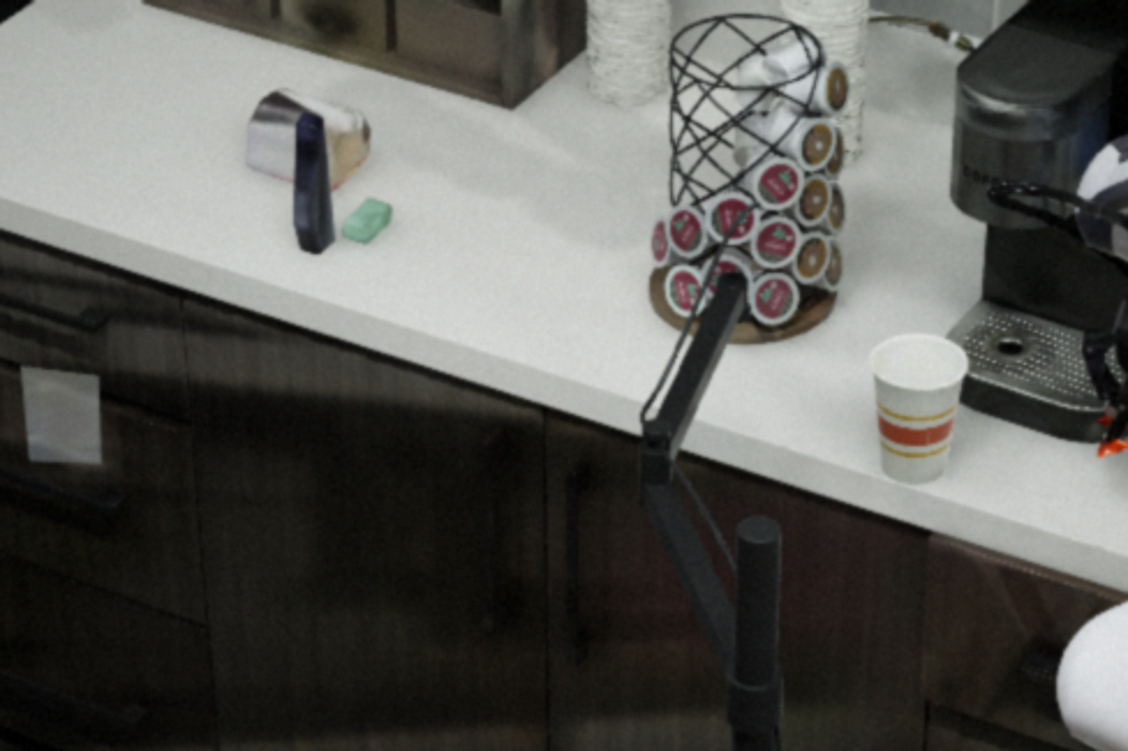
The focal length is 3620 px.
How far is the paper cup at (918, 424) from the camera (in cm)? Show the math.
Real size ≈ 13.4 cm
Endpoints: (918, 335), (918, 484)
Apparent size = 484 - 335 = 149 px
Depth = focal length × real size / apparent size = 3620 × 13.4 / 149 = 325.6 cm
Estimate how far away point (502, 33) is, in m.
3.749
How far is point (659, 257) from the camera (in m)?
3.437
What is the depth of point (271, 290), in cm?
352.4
